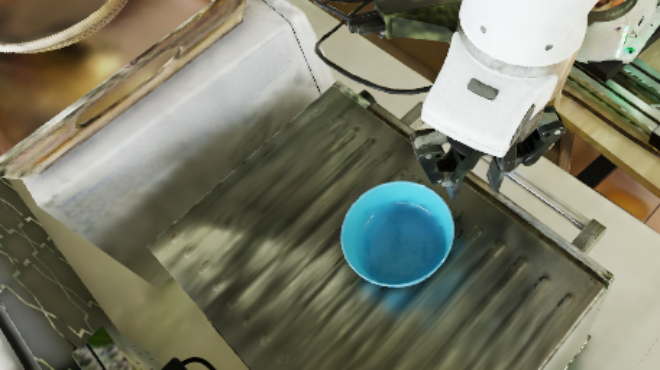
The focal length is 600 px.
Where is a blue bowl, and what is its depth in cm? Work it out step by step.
Pixel: (407, 231)
Edges: (341, 234), (454, 234)
Size in pixels = 454 - 341 = 113 px
Real size ≈ 11.7 cm
Distance = focal length × real size / size in pixels = 600 × 11.7 / 113 = 62.1 cm
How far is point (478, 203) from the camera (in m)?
0.664
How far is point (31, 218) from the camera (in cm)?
101.4
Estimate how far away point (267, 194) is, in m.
0.710
